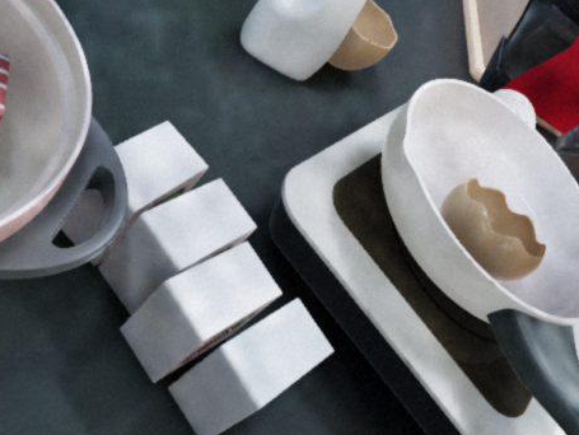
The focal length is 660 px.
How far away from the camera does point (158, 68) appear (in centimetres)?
28.6

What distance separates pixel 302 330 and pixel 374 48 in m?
0.18

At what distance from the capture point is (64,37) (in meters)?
0.19

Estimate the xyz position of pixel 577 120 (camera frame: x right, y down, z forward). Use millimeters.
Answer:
(203, -69, 457)

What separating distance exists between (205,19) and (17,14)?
0.14 meters

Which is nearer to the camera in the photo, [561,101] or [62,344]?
[62,344]

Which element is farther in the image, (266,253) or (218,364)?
(266,253)

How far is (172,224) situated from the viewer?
19.8cm

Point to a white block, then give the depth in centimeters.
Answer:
(219, 291), 19.6 centimeters

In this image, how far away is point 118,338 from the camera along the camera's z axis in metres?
0.21

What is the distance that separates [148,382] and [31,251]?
2.75 inches

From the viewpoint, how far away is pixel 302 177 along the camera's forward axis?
25.0cm

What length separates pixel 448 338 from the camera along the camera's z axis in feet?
0.82

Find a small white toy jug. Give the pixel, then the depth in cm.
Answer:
(280, 26), 31.1 cm

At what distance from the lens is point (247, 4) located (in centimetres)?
34.9

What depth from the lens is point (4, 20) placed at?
0.651 ft

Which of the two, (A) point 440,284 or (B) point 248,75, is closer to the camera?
(A) point 440,284

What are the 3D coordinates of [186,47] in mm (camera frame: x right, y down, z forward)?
(-47, -78, 303)

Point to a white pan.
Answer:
(453, 120)

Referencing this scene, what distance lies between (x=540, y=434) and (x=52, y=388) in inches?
6.96
